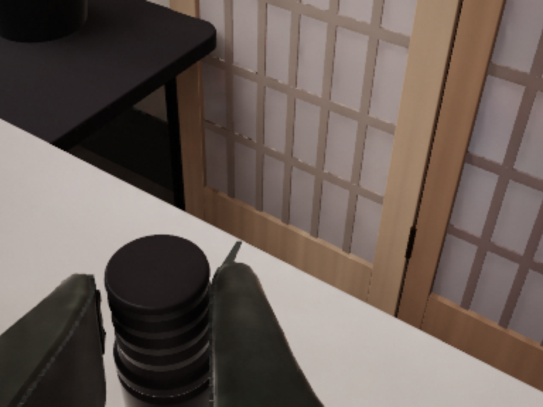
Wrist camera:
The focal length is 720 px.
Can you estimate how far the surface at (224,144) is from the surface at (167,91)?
Approximately 13.2 centimeters.
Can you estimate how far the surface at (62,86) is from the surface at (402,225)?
Approximately 46.8 centimeters.
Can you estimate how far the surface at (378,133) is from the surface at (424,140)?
Approximately 7.0 centimeters.
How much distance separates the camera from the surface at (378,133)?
Approximately 91.3 centimeters.
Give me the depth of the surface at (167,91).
Approximately 101.3 centimeters.
